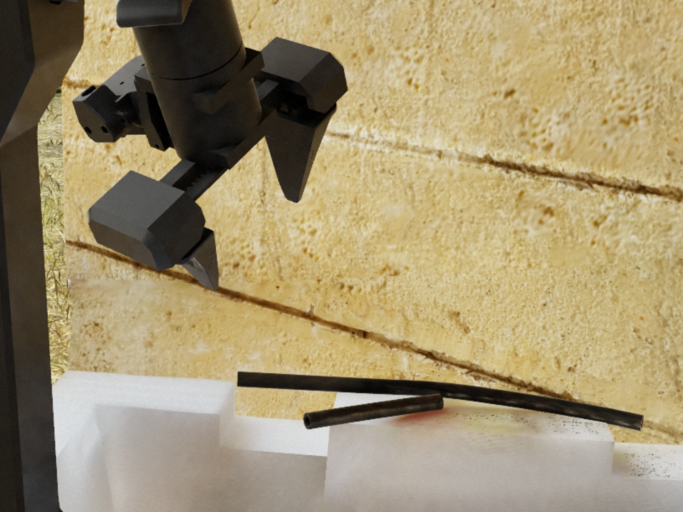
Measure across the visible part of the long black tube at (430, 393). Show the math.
Real size ≈ 29.6 cm
Edge pixels: (237, 373), (643, 417)
Size in the image = √((643 - 237)² + (417 - 373)²) = 408 px
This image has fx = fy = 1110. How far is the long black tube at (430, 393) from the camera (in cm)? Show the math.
Depth = focal length × real size / size in the image = 1110 × 29.6 / 408 = 80.5 cm
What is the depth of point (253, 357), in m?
1.275
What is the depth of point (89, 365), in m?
1.465
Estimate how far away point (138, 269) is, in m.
1.368
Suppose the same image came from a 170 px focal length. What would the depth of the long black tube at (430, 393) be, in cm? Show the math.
Depth = focal length × real size / size in the image = 170 × 29.6 / 408 = 12.3 cm
